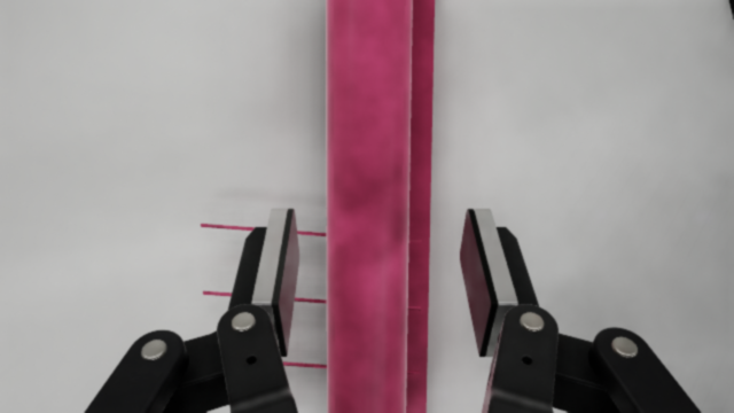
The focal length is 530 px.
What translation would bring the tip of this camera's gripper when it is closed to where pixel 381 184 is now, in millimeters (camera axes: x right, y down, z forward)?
(1, -14, 9)

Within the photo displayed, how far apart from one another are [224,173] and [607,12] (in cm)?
15.5

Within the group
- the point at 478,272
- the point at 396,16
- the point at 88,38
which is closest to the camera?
the point at 478,272

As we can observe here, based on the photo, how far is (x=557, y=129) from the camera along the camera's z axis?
0.202 m

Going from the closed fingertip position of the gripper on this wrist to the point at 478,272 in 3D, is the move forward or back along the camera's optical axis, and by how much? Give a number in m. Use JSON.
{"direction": "back", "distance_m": 0.022}

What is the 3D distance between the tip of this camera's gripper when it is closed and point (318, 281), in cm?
5.5

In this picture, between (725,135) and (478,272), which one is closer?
(478,272)

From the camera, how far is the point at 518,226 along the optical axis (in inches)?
8.11

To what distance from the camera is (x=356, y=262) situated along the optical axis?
0.174 meters

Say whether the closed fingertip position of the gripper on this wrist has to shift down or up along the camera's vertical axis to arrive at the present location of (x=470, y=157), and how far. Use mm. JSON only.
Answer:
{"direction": "up", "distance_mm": 26}

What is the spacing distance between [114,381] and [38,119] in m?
0.134

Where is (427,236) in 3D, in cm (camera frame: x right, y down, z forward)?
(2.3, 1.2, 20.2)

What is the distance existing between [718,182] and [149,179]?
0.716 feet

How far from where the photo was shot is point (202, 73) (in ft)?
0.645

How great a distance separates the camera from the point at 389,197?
0.172m

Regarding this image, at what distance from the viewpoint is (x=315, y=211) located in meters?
0.204

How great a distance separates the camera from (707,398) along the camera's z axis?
21.6cm

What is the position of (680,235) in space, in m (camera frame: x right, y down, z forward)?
(0.123, 0.011, 0.208)

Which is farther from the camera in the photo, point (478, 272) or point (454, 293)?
point (454, 293)

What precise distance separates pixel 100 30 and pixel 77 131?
0.125ft

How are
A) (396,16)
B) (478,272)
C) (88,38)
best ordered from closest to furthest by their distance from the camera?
(478,272)
(396,16)
(88,38)

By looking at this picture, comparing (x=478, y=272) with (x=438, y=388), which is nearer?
(x=478, y=272)

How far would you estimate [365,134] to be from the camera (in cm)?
16.8

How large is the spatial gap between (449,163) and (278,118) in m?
0.067

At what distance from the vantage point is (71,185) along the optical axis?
7.90 inches

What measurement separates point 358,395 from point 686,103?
0.162 m

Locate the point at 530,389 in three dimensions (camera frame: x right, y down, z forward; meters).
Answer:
(0.032, 0.036, 0.105)
